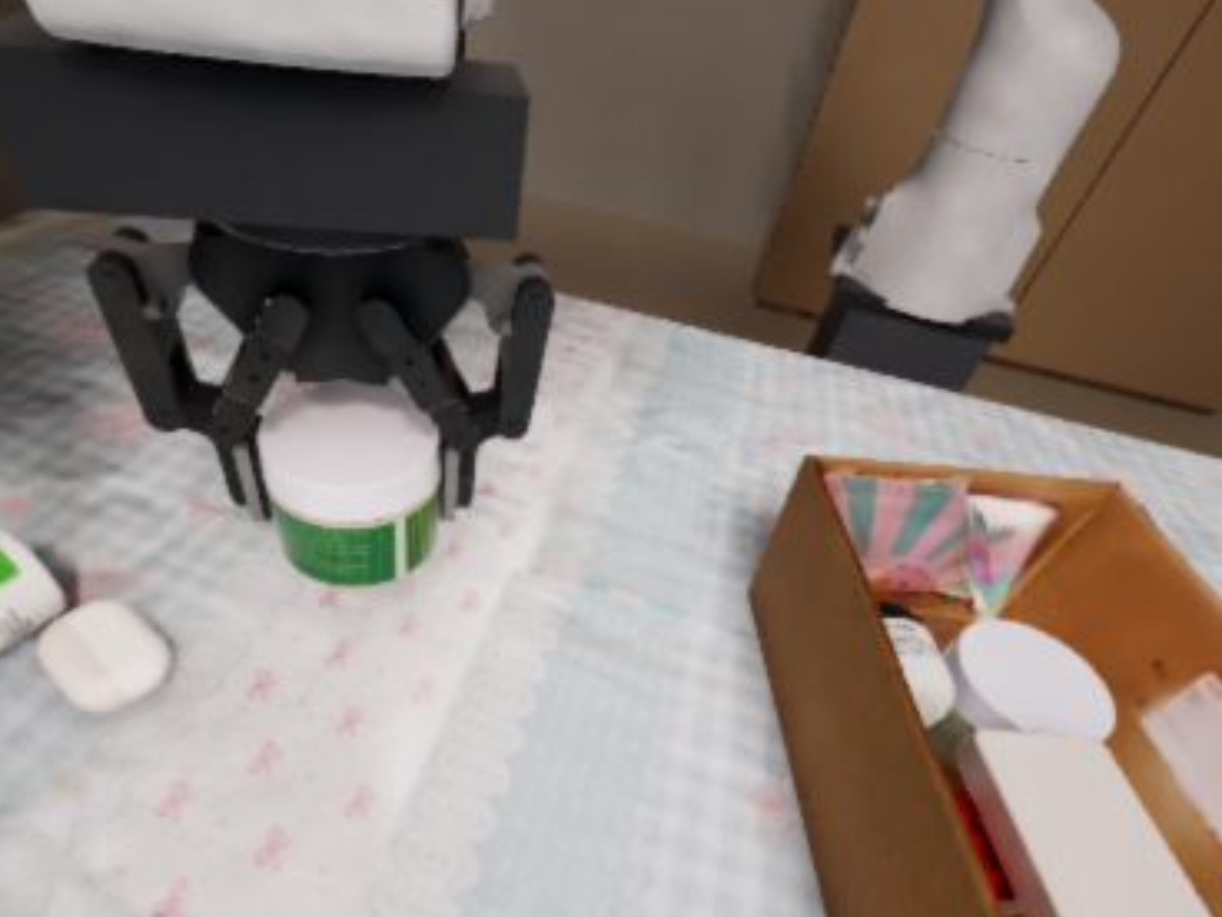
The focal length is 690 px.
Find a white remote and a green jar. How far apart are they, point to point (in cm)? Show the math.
White remote: pixel (1070, 848), depth ~ 23.5 cm
Green jar: pixel (350, 566), depth ~ 26.4 cm
Difference in the image plane ~ 27.2 cm
Depth difference = 26.4 - 23.5 = 2.9 cm
Distance = sqrt(difference in the image plane**2 + depth difference**2) = sqrt(27.2**2 + 2.9**2) = 27.4 cm
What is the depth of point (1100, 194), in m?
1.473
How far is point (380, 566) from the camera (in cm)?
26.8
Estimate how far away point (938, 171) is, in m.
0.628
